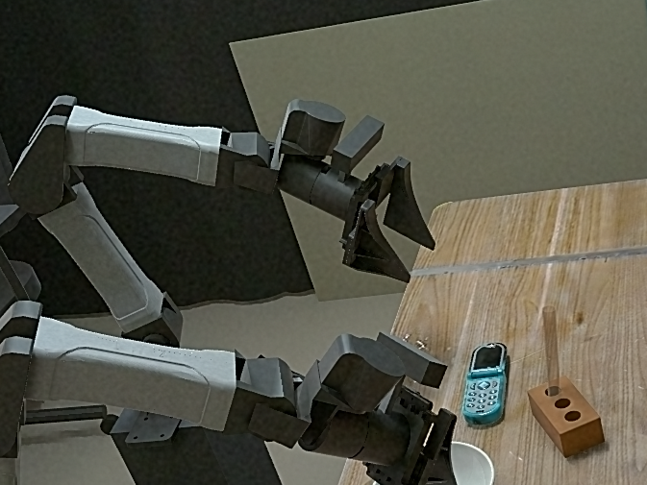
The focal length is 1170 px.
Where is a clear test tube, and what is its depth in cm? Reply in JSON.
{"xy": [555, 374], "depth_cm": 139.1}
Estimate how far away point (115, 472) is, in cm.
303.5
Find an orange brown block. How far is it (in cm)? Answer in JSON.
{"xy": [561, 410], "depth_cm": 137.8}
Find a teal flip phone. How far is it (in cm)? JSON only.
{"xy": [481, 410], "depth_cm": 144.4}
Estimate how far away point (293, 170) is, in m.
1.464
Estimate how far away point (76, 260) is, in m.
1.494
